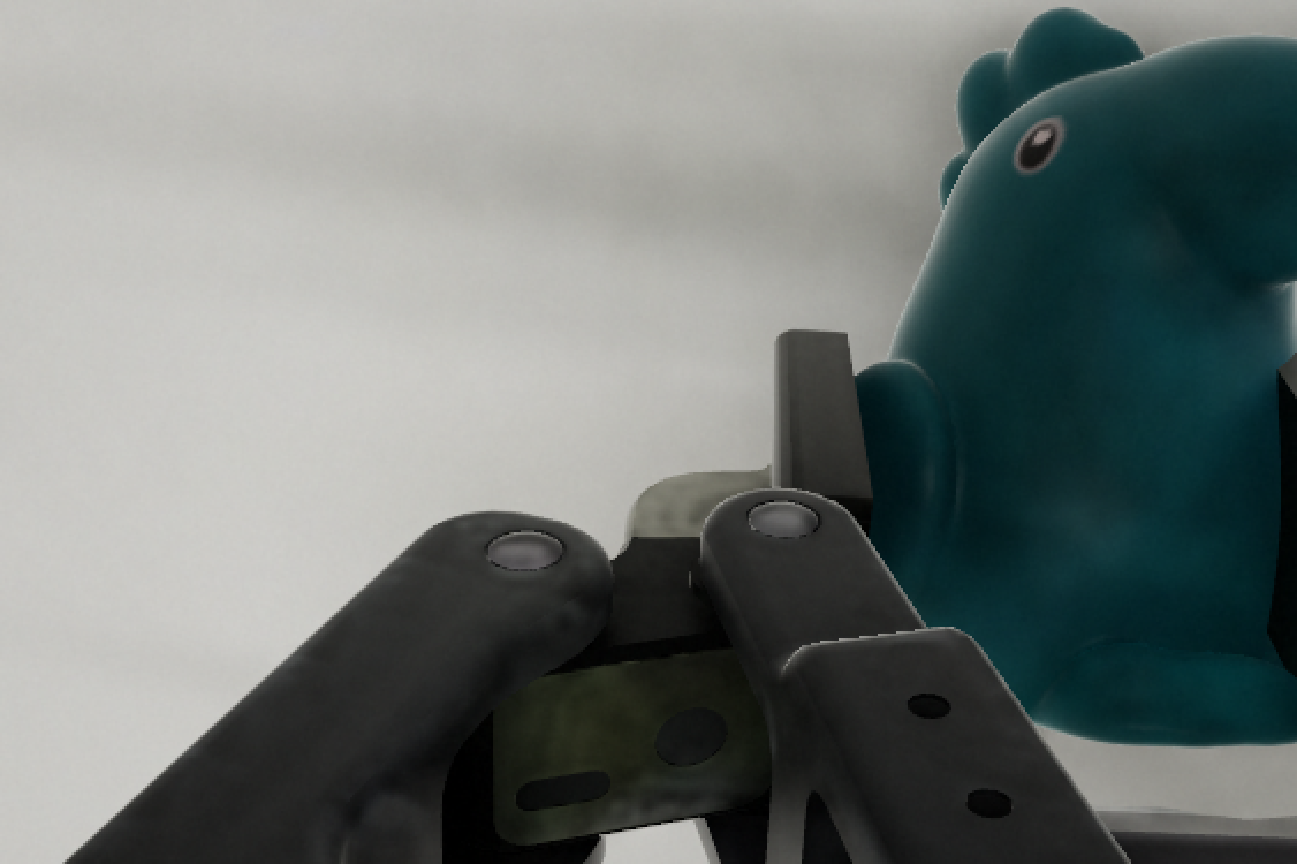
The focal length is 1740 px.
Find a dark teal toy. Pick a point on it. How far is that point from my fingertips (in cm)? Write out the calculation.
Where the fingertips would meet: pixel (1032, 421), depth ≈ 17.1 cm
Dark teal toy: pixel (1044, 441), depth ≈ 15.3 cm
Forward = object depth - fingertip depth = 15.3 - 17.1 = -1.8 cm
Right of the fingertips ≈ -0.2 cm
Down from the fingertips ≈ 0.2 cm
Straight-line distance = sqrt(forward^2 + right^2 + down^2) = sqrt((-1.8)^2 + (-0.2)^2 + 0.2^2) = 1.8 cm
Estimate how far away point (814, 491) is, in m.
0.13
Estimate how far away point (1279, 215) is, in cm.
14.8
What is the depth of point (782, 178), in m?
0.22
